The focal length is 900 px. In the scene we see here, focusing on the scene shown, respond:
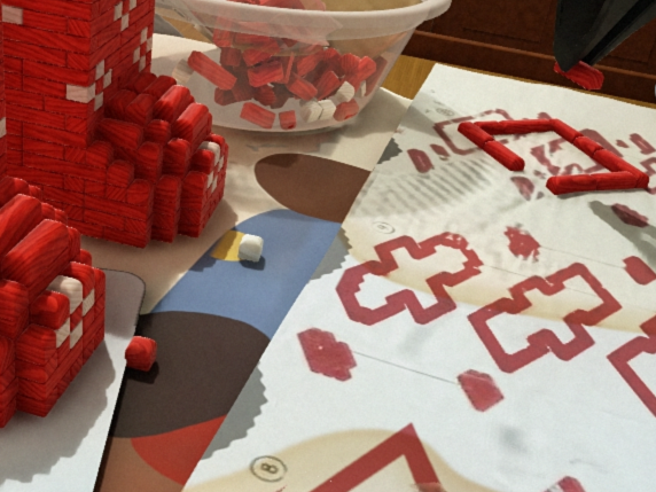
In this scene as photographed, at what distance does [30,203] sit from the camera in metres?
0.232

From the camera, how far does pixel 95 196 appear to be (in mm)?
310

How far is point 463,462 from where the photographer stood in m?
0.247

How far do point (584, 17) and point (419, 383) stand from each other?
19.5 cm

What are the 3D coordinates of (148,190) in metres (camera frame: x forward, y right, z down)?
(0.307, -0.062, -0.019)

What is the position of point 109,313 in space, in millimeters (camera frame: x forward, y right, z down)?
(275, -68, 21)

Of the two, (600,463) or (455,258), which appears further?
(455,258)

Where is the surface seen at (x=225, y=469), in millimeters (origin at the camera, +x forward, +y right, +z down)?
(228, -26, 57)

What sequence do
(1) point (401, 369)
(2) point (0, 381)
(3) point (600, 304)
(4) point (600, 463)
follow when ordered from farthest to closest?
(3) point (600, 304) → (1) point (401, 369) → (4) point (600, 463) → (2) point (0, 381)

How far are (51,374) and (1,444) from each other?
0.021 meters

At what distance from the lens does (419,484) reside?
0.777 ft

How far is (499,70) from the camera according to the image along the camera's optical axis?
5.680ft

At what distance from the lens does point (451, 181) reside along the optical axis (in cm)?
40.9

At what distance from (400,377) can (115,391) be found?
0.284ft

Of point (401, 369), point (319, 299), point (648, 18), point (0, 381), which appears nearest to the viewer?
point (0, 381)

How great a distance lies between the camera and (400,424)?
0.256 meters

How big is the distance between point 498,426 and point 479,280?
0.082 metres

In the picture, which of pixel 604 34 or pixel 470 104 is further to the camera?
pixel 470 104

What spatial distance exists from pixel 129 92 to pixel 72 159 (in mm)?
34

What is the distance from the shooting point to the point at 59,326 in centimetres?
22.6

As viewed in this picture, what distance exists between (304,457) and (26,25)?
0.164m

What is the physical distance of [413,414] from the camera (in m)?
0.261

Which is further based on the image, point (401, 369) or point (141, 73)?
point (141, 73)
